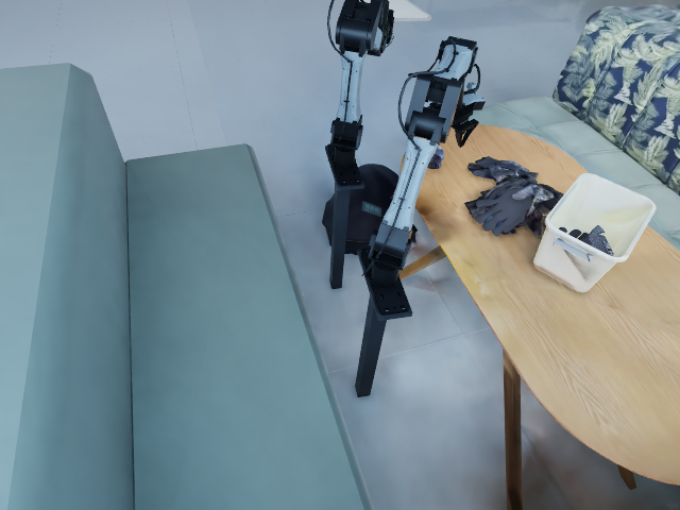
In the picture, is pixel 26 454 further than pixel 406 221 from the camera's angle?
No

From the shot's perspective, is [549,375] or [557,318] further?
[557,318]

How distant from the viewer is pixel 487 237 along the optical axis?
1204 mm

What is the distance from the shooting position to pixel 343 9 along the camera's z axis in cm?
111.2

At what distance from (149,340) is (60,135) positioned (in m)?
0.540

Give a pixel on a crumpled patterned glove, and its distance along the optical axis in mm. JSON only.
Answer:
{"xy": [511, 169], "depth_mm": 1360}

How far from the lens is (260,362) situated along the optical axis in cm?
111.2

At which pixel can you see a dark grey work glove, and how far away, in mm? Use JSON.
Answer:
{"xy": [513, 215], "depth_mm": 1196}

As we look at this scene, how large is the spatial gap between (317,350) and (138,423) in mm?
438

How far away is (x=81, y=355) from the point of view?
784 millimetres

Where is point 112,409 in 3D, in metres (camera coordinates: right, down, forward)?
(-0.449, 0.305, 0.889)

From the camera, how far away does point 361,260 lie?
3.678 feet

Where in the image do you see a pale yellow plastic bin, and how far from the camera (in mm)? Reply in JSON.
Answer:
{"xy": [632, 217], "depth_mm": 1143}

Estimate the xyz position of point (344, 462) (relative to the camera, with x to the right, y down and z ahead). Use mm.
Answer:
(10, 444, 964)

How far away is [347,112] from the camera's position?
1.245 meters

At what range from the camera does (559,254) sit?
105.6 centimetres

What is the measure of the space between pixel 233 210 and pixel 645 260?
1.192 meters

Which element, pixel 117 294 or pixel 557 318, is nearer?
pixel 557 318

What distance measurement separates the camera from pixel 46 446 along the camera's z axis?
0.631 meters

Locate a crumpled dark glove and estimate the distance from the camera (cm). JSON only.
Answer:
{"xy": [492, 196], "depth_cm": 124.7}

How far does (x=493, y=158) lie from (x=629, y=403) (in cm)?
80.1
